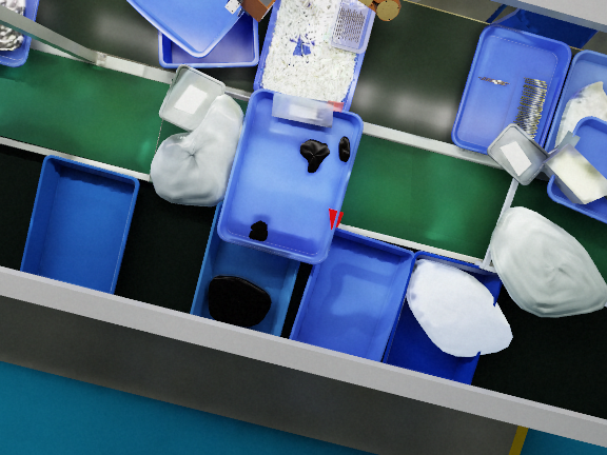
Check: the blue tray near (301, 208) nearer than 11 feet to camera?
yes
In this picture, how far from the camera is the white bag near (555, 270)? (Unit: feet)
5.0
Which has more distance from the camera: the surface at (290, 25) or the surface at (59, 323)?
surface at (59, 323)
how far away is the surface at (222, 169) from the camera in this shot
(Unit: feet)
5.0
